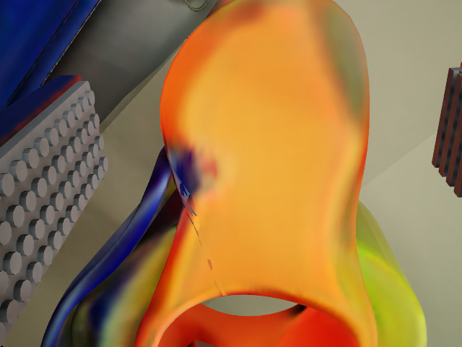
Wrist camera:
Input: Work out how the tool tip must move in its own frame to touch the spot at (422,155). Use centimeters. Use a full sentence.
Output: In gripper coordinates, the offset from the fingertips to the spot at (422,155) is 9.8 cm right, 8.0 cm down and 14.0 cm forward.
Input: What is the remaining forward travel for the fingers to reach the spot at (416,232), in centimeters? Use a full sentence.
Output: Along the gripper's pointing direction, the spot at (416,232) lies ahead of the fingertips by 14.1 cm.
Input: how far ahead of the gripper tips is the spot at (65,30) along its axis
Use centimeters. Use a full sentence.
Output: The gripper's remaining advance to be level with the spot at (65,30) is 13.1 cm.
